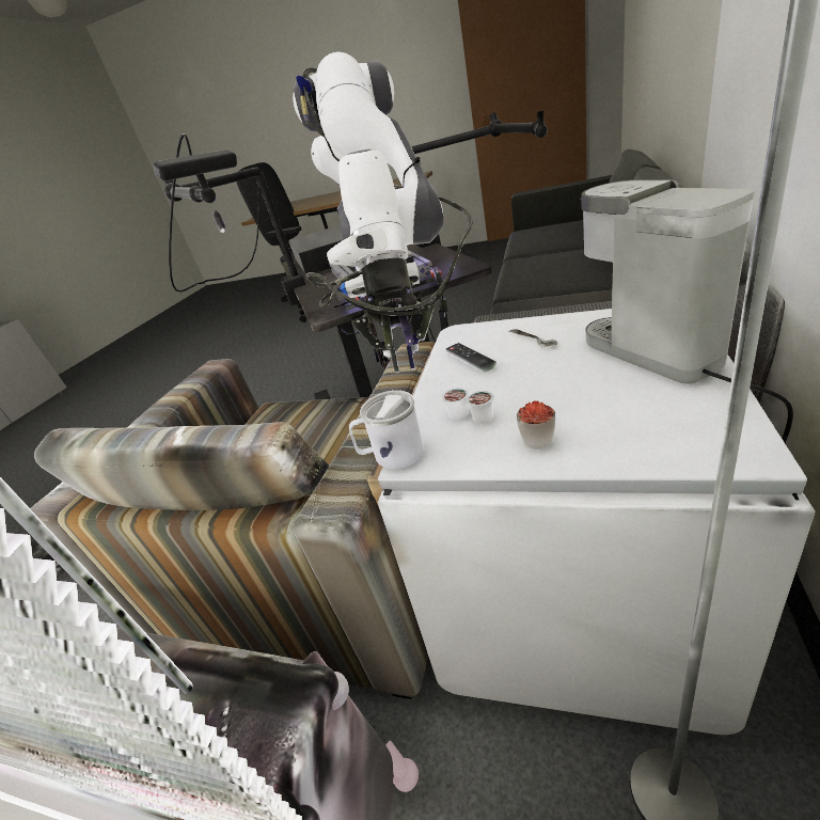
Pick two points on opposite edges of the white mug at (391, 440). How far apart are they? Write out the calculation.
Physical size ≈ 11.9 cm
Endpoints: (355, 448), (421, 434)
Apparent size = sqrt((421 - 355)^2 + (448 - 434)^2) = 67 px
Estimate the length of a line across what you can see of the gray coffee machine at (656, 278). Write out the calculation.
Physical size ≈ 32.6 cm
Endpoints: (646, 369), (669, 179)
Apparent size = sqrt((669 - 646)^2 + (369 - 179)^2) = 191 px
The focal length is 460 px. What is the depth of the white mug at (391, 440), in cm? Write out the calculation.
Depth = focal length * physical size / apparent size = 460 * 11.9 / 67 = 81.7 cm
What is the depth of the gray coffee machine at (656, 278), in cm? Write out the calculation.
Depth = focal length * physical size / apparent size = 460 * 32.6 / 191 = 78.5 cm
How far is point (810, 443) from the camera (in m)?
0.992
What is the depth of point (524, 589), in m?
0.799
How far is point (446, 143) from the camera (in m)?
1.604
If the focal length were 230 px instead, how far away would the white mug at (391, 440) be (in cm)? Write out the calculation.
Depth = focal length * physical size / apparent size = 230 * 11.9 / 67 = 40.9 cm
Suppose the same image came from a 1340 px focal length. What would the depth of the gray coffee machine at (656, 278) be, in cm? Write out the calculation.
Depth = focal length * physical size / apparent size = 1340 * 32.6 / 191 = 228.7 cm
